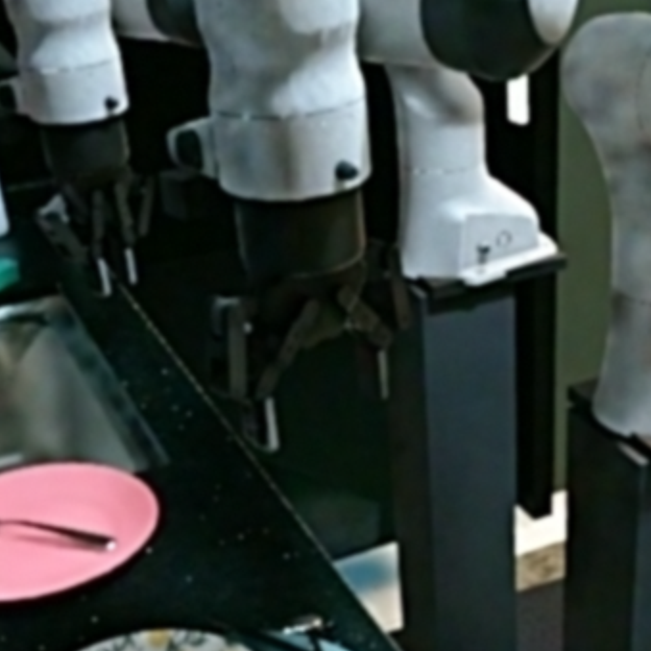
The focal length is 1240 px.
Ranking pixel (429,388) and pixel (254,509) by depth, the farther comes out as pixel (429,388).
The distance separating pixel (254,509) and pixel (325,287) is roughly 1.5 ft.
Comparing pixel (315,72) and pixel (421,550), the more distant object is pixel (421,550).
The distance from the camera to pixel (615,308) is 4.0 ft.
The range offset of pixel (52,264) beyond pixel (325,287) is 3.5 ft.
